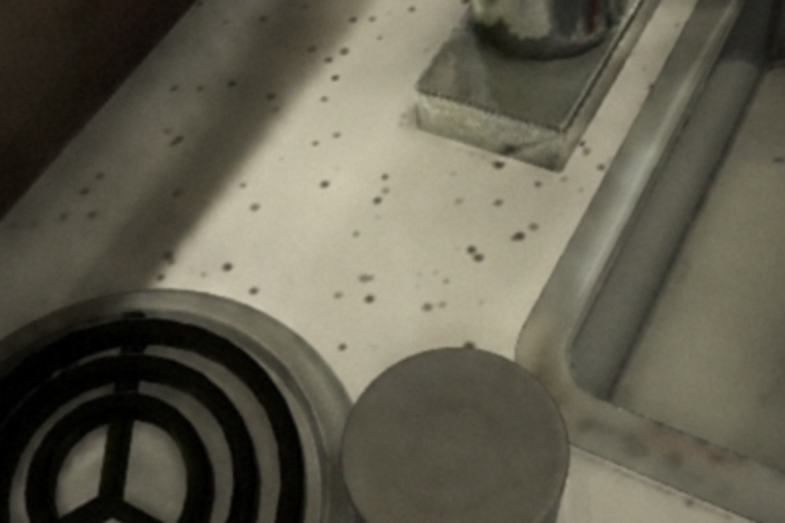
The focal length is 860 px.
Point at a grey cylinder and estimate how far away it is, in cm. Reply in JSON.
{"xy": [432, 520], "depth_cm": 15.1}
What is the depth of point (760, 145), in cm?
34.1
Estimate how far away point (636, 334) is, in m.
0.30
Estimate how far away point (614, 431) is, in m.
0.22
